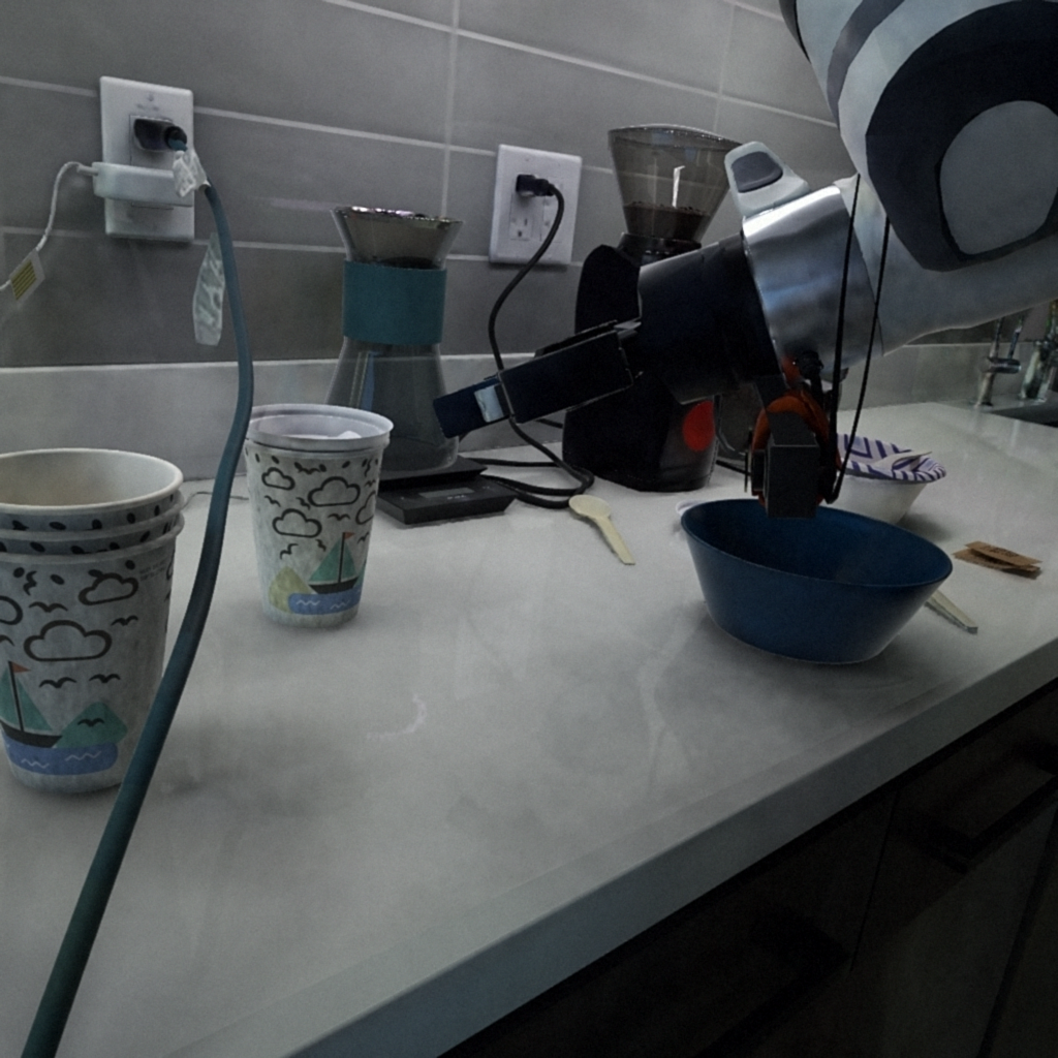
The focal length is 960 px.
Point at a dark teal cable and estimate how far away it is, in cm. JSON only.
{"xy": [93, 903], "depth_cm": 28.7}
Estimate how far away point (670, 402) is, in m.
0.927
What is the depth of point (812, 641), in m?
0.593
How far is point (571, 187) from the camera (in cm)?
104.1
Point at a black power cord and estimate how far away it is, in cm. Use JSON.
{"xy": [556, 492], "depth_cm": 90.8}
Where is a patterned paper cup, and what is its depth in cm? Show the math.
Location: (320, 507)
Endpoints: (253, 532), (370, 533)
Apparent size = √((370 − 253)² + (533 − 532)²) = 117 px
Actual size ≈ 6.9 cm
Depth = focal length × actual size ÷ apparent size = 960 × 6.9 ÷ 117 = 56.6 cm
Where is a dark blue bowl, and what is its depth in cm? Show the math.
Location: (842, 588)
Endpoints: (692, 559), (922, 605)
Apparent size = √((922 − 692)² + (605 − 559)²) = 235 px
Actual size ≈ 14.2 cm
Depth = focal length × actual size ÷ apparent size = 960 × 14.2 ÷ 235 = 58.0 cm
